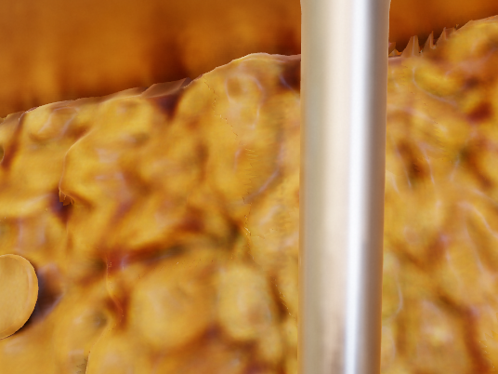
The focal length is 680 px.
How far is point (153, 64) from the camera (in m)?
0.266
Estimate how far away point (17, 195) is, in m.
0.242
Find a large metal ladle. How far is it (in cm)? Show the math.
Pixel: (357, 47)
Edges: (299, 210), (384, 211)
Apparent size = sqrt((384 - 299)^2 + (211 - 210)^2) = 85 px
True size: about 1.7 cm
Distance from the camera = focal length * true size / apparent size = 680 * 1.7 / 85 = 13.6 cm
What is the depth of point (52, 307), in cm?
22.4
